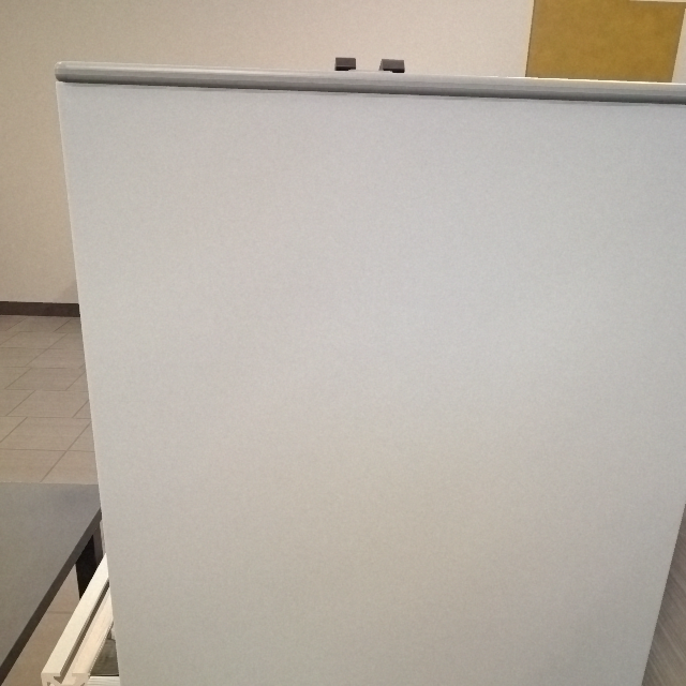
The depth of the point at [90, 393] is 378 mm.
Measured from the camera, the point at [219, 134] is 330 mm away.
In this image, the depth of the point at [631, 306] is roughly 362 mm.
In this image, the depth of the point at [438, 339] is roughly 368 mm.
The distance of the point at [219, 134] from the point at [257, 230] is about 53 mm.
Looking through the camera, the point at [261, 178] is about 338 mm away.
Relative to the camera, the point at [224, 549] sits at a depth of 415 mm.
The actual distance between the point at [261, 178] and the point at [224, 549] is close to 239 mm.
